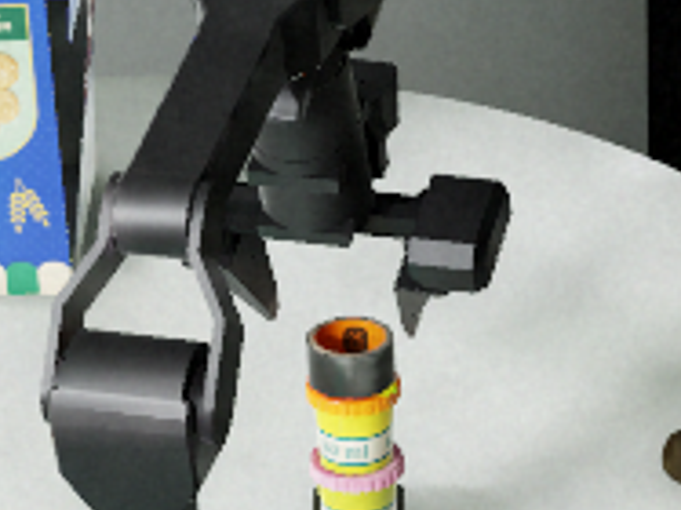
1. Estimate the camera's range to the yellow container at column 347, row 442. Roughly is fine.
Roughly 2.7 meters
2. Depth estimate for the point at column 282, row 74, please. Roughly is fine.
Roughly 2.4 meters
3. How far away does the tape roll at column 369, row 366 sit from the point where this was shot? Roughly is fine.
Roughly 2.6 meters
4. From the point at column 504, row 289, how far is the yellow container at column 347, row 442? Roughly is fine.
Roughly 0.4 meters
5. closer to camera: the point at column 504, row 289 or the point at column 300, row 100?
The point at column 300, row 100
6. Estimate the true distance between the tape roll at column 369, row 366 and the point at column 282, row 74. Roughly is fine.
Roughly 0.3 meters
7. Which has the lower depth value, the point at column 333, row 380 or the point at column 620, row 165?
The point at column 333, row 380
